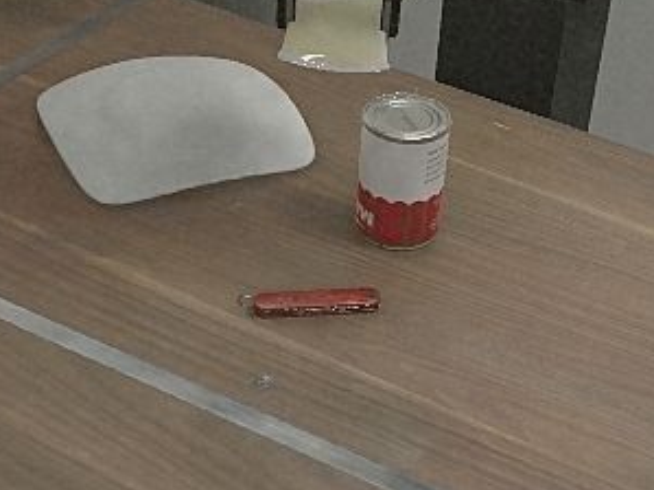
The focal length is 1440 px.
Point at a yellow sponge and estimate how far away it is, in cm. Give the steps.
Position in the image: (322, 22)
Edges: (284, 37), (382, 31)
Size in the image = √((382 − 284)² + (37 − 31)²) = 98 px
Physical size ≈ 7.3 cm
Distance = focal length × physical size / size in the image = 1440 × 7.3 / 98 = 107.3 cm
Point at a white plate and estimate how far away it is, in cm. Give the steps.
Position in the image: (178, 117)
Edges: (56, 146), (290, 99)
Size in the image = √((290 − 56)² + (146 − 99)²) = 239 px
Physical size ≈ 20.7 cm
Distance = focal length × physical size / size in the image = 1440 × 20.7 / 239 = 124.7 cm
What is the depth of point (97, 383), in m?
0.96
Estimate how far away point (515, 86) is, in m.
1.56
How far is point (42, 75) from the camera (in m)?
1.30
